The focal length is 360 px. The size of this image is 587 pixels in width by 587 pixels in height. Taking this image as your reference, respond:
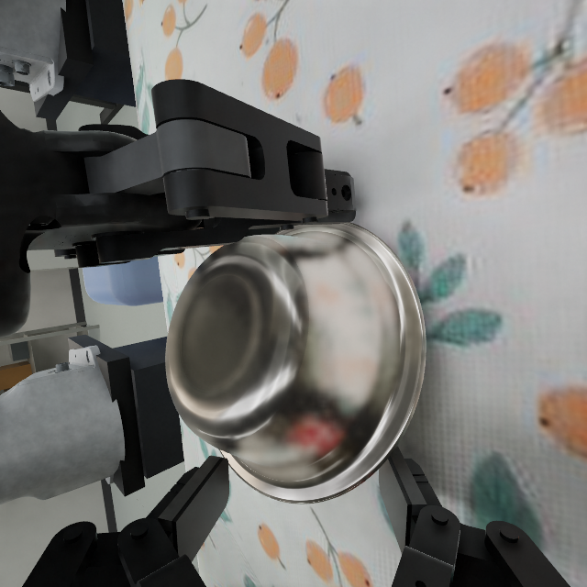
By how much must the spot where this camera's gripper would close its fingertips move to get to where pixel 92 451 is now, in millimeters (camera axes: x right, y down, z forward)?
(-233, 105, 253)

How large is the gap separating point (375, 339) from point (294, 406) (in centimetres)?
3.9

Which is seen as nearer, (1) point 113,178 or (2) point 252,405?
(1) point 113,178

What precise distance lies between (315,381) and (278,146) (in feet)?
0.238

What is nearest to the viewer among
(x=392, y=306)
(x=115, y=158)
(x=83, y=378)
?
(x=115, y=158)

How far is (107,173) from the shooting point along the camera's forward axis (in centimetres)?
8.5

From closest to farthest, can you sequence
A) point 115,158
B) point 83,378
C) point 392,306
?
point 115,158 → point 392,306 → point 83,378

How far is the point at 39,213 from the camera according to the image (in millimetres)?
79

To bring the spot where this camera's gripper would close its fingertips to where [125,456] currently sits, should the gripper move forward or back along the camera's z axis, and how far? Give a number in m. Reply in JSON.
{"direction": "forward", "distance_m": 0.280}

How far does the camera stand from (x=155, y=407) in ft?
1.483

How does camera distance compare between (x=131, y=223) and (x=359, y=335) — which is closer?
(x=131, y=223)

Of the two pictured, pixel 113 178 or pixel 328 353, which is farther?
pixel 328 353

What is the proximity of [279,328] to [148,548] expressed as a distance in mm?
73

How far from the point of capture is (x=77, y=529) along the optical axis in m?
0.108

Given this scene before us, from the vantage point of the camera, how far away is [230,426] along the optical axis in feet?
0.407

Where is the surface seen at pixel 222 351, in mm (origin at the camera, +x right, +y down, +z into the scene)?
(-26, 22, 134)

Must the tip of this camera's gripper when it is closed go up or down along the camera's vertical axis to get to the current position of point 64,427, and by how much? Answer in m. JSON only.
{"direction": "down", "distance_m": 0.073}

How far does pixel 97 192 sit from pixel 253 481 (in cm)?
13.6

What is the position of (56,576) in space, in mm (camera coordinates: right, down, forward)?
(-62, 74, 95)

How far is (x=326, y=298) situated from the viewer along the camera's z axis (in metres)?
0.126

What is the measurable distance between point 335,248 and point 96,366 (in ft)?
1.336

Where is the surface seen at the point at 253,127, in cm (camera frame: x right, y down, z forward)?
(-0.9, -3.9, 8.5)

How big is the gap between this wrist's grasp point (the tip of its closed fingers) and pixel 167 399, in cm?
35.0

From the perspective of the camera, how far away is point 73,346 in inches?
21.38

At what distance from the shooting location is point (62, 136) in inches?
3.20

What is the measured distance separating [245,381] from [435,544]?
7.4 cm

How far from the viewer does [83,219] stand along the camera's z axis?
0.085 metres
